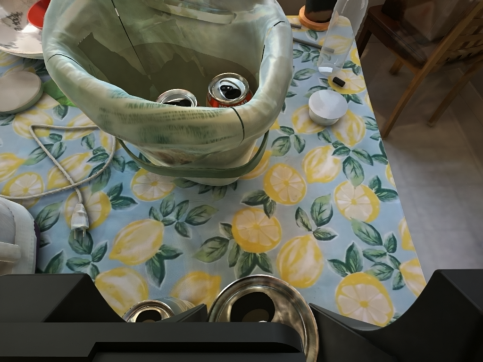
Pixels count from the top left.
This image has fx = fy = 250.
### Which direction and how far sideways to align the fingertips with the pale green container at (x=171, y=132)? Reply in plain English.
For the fingers to line up with the pale green container at (x=171, y=132), the hand should shift 8.4 cm left.

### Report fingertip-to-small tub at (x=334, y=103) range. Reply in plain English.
Right now, the small tub is 44.0 cm from the gripper tips.

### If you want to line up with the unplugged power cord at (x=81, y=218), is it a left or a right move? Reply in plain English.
From the hand's current position, the unplugged power cord is to the left.

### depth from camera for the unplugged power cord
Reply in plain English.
The unplugged power cord sits 39.9 cm from the camera.

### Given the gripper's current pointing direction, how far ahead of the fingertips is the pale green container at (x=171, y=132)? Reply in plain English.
The approach-axis offset between the TCP and the pale green container at (x=171, y=132) is 15.1 cm.

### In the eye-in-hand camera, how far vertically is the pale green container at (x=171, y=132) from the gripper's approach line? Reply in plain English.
To bring the jaws onto the pale green container at (x=171, y=132) vertically in the wrist view, the gripper should travel 6.9 cm up.

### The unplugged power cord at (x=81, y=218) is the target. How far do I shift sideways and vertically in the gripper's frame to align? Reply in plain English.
To center the unplugged power cord at (x=81, y=218) on the tool axis, the gripper moves 26.6 cm left and 8.7 cm down.

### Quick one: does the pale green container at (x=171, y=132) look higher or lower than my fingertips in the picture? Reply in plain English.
In the picture, the pale green container at (x=171, y=132) appears higher than the fingertips.

